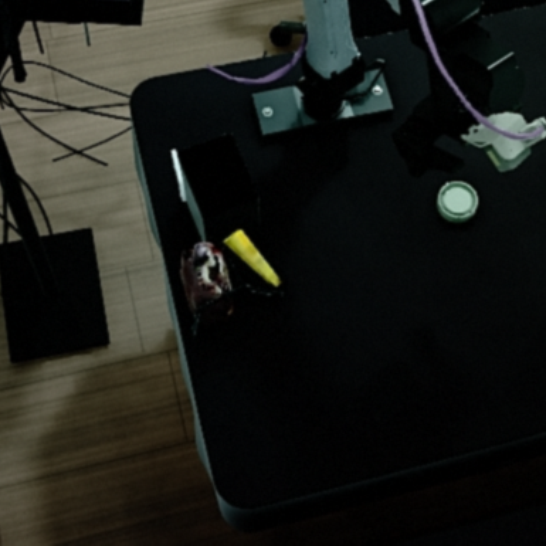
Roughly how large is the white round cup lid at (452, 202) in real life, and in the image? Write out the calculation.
Real size ≈ 6.2 cm
Edges: (437, 202), (477, 202)
Apparent size = 477 - 437 = 40 px
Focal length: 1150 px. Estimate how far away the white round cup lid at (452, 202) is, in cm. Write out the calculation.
Distance from the camera = focal length × real size / apparent size = 1150 × 6.2 / 40 = 178.2 cm
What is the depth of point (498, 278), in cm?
172.0
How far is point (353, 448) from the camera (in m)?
1.604
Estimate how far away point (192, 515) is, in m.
2.282
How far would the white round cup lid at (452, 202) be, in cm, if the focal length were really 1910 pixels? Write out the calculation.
Distance from the camera = focal length × real size / apparent size = 1910 × 6.2 / 40 = 296.1 cm
